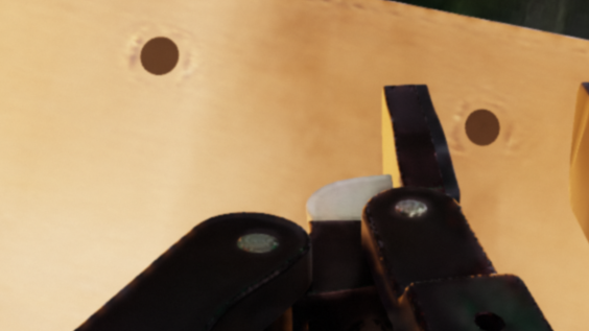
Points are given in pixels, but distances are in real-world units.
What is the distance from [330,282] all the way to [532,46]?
157mm

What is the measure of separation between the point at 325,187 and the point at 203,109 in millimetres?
126

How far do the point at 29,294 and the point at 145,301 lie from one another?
170 mm

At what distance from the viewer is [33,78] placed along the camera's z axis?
0.27 meters

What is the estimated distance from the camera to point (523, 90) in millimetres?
265

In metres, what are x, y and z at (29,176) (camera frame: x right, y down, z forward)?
(-0.065, 0.003, 0.268)

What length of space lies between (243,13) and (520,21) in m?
0.89

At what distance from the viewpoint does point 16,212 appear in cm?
26.9

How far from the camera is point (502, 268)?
0.27m

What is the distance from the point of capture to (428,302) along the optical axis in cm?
10.0

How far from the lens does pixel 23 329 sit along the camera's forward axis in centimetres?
27.2

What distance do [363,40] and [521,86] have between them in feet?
0.13

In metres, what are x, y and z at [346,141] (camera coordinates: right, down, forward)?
(0.013, -0.006, 0.267)

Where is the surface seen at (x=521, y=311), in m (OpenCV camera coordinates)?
(0.021, 0.013, 0.099)

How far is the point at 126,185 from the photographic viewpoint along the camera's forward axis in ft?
0.88

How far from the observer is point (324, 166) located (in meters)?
0.27

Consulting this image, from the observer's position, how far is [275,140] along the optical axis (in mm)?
267
